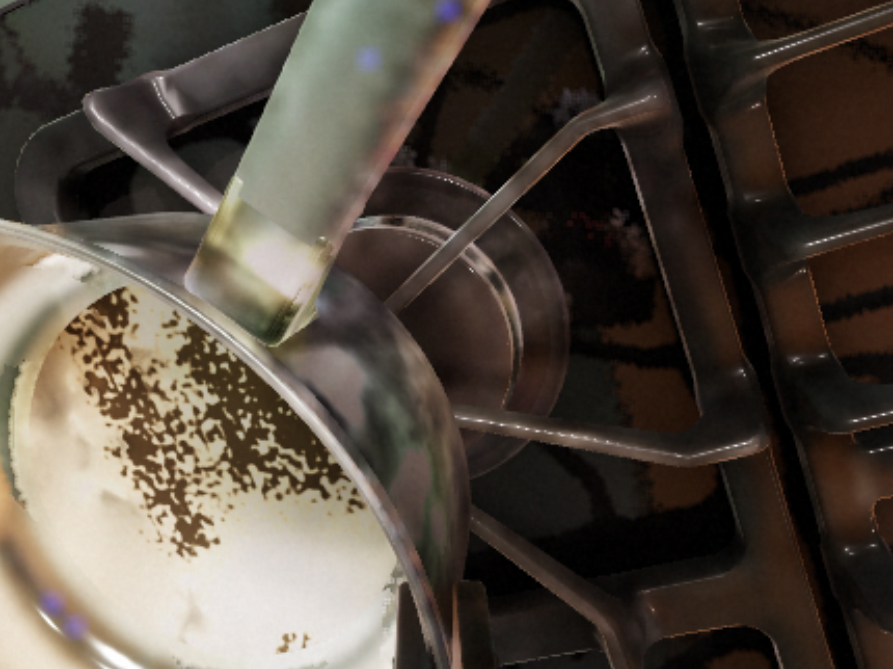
Find the offset of the grate near (632, 79) from the fingertip point, expressed in the gripper frame. Answer in a sentence.

The hand-frame displacement from the fingertips to the grate near (632, 79) is 5.7cm to the right, 11.3cm up and 8.7cm forward.

